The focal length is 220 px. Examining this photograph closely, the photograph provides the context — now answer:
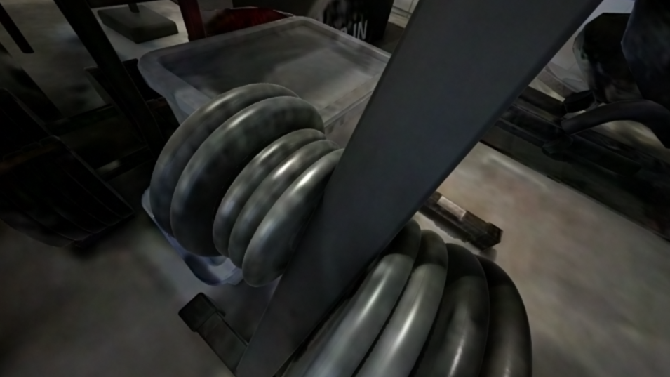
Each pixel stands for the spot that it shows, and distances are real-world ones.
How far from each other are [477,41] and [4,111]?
80.9 cm

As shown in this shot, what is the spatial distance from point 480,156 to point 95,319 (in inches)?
50.60

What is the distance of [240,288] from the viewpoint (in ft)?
1.592

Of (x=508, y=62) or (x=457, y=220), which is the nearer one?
(x=508, y=62)

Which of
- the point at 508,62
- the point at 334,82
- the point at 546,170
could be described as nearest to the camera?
the point at 508,62

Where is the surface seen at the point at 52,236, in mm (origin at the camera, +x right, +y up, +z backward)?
(-518, -88, -374)

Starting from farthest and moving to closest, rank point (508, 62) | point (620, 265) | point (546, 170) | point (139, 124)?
point (546, 170), point (620, 265), point (139, 124), point (508, 62)

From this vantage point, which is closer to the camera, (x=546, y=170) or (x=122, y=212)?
(x=122, y=212)

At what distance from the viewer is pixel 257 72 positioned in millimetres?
345

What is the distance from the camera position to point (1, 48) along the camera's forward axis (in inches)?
18.57

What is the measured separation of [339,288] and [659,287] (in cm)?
118.3

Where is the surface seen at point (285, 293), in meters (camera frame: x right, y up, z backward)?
(-0.046, -0.096, -0.195)

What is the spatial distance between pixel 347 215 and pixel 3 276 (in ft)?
2.485

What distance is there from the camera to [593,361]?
21.52 inches

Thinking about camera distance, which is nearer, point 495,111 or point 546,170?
point 495,111

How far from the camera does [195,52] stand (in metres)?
0.340

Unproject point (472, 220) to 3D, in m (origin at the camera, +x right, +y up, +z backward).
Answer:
(0.385, -0.093, -0.629)

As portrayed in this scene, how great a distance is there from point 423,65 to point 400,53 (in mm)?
11

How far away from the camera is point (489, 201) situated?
804 mm

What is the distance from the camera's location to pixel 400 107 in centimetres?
10.0

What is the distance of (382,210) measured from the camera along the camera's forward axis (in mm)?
122

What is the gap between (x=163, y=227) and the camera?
5.94 inches

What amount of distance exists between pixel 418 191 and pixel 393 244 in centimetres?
4.6
